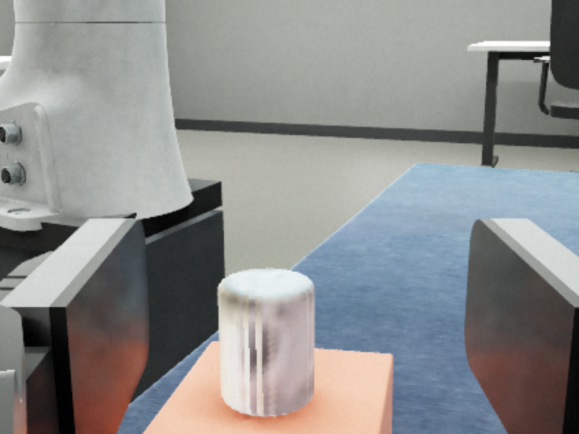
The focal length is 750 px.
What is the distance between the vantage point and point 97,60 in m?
0.53

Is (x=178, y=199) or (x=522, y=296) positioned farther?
(x=178, y=199)

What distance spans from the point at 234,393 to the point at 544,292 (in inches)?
2.21

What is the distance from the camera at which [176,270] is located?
23.06 inches

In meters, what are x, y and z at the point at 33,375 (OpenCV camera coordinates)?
(-0.023, 0.014, 0.066)

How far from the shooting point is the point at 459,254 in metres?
0.51

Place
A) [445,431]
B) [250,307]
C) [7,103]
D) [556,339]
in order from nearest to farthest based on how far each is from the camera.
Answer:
[556,339] < [250,307] < [445,431] < [7,103]

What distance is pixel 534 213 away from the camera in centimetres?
61.8

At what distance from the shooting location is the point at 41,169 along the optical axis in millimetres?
535

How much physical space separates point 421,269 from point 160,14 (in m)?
0.27

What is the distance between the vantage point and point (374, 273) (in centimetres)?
47.4

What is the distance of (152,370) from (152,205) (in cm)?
12.6

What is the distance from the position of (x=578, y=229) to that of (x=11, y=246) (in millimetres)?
420

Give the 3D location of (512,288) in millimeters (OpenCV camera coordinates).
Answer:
(26, 8, 88)

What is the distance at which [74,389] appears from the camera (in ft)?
0.24

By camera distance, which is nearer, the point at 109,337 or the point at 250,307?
the point at 109,337

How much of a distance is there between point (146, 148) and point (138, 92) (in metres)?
0.04

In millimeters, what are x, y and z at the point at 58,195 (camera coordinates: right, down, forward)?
(-163, -15, 529)

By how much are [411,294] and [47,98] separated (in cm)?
28.5

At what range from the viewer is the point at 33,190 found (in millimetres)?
545

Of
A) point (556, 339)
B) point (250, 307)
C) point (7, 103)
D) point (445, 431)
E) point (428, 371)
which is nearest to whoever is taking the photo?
point (556, 339)

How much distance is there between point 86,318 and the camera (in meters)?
0.08
